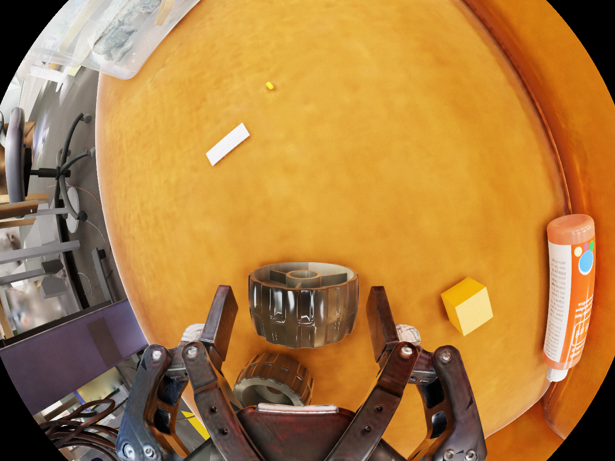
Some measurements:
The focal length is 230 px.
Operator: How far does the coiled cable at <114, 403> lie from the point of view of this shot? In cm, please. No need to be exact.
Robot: 14 centimetres
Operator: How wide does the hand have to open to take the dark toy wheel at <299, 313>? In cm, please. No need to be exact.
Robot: 5 centimetres
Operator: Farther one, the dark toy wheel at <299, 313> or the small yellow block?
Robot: The small yellow block
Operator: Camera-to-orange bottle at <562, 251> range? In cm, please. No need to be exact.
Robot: 9 centimetres
